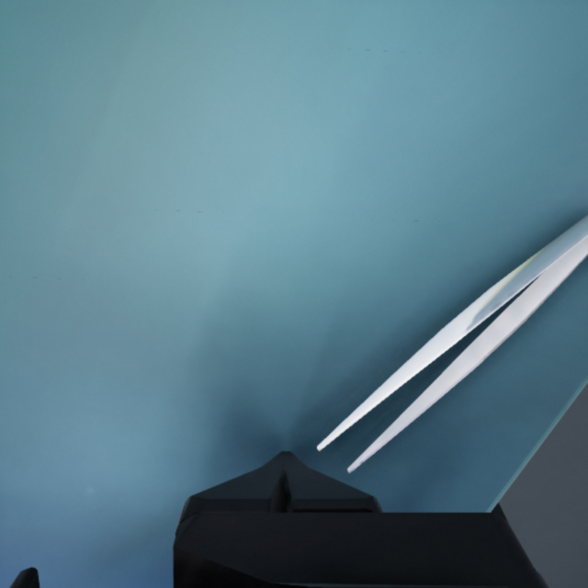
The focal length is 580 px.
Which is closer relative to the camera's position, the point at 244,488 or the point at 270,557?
the point at 270,557

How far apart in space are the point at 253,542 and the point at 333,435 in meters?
0.079

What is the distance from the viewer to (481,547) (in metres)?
0.113

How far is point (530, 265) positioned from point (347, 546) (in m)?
0.103

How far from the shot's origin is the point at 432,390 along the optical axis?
191 mm

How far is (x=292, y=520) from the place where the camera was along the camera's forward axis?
4.76 inches

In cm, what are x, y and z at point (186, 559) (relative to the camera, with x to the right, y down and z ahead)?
(-2.1, 5.2, 11.4)

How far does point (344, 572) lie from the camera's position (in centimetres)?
11.0

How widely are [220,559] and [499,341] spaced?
0.108 metres

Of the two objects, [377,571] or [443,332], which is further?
[443,332]

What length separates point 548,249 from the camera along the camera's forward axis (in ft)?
0.571

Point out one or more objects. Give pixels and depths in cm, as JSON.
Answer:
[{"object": "silver metal tweezers", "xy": [564, 245], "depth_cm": 17.0}]

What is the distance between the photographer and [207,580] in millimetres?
114

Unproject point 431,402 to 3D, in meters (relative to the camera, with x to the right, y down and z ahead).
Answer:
(0.044, 0.035, 0.187)

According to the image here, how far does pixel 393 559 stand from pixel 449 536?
0.013 metres

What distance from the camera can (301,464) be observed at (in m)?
0.172

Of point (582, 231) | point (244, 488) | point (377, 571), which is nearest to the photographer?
point (377, 571)

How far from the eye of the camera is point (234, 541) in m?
0.117
